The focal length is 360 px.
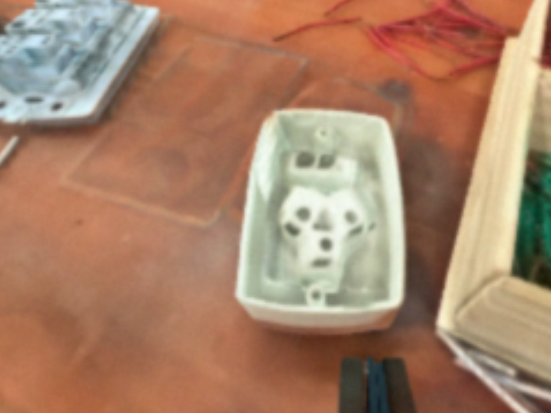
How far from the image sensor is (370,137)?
0.16 metres

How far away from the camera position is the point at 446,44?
204mm

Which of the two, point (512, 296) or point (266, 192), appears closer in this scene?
point (512, 296)

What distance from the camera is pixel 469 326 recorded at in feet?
0.39

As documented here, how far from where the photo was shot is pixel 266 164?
0.16 metres

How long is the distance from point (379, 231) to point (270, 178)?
2.18 inches

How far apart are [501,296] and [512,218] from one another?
0.071 ft

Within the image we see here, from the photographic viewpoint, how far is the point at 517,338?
105 mm

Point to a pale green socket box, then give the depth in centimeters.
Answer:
[323, 206], 13.7 centimeters

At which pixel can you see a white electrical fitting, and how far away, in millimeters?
(54, 51), 213 millimeters

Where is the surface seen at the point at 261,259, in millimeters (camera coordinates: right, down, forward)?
(0, 19, 157)

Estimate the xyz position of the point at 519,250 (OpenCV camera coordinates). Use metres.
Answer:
(0.100, 0.017, 0.128)

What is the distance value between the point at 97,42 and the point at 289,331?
0.659ft

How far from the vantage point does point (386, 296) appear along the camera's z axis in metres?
0.14

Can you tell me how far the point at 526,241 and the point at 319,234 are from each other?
3.32 inches

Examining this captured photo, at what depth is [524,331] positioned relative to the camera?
3.88 inches

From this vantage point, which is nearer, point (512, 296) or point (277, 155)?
point (512, 296)

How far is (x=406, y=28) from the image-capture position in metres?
0.22
